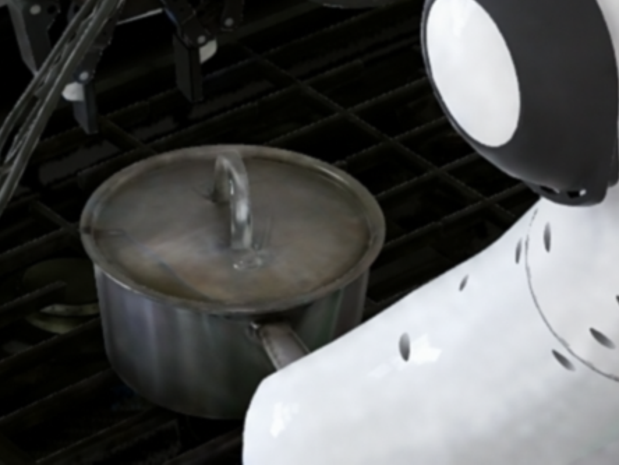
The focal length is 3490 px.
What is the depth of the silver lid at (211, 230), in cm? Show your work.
True size ≈ 19.4 cm
Edges: (79, 230), (384, 230)
Size in the image = 384 - 79 = 305 px
Depth = focal length * true size / size in the image = 3490 * 19.4 / 305 = 222.0 cm
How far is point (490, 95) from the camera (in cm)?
143.7
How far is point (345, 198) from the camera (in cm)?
226.1
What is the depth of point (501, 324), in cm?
159.3
